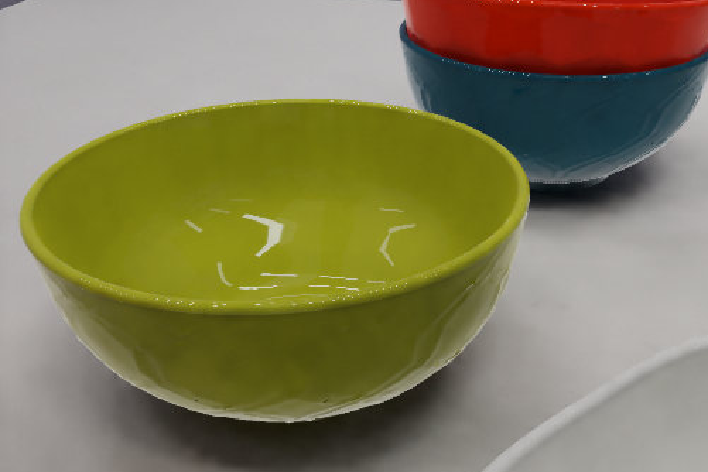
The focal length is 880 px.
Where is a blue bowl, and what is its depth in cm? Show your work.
Position in the image: (628, 118)
Edge pixels: (415, 102), (690, 115)
Apparent size = √((690 - 415)² + (115 - 102)²) = 275 px
Actual size ≈ 9.5 cm
Distance from the camera = focal length × actual size / apparent size = 880 × 9.5 / 275 = 30.4 cm
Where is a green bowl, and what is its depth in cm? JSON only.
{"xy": [355, 262], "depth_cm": 25.3}
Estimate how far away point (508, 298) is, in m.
0.26
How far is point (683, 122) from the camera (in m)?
0.31
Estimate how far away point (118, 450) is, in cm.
20.4
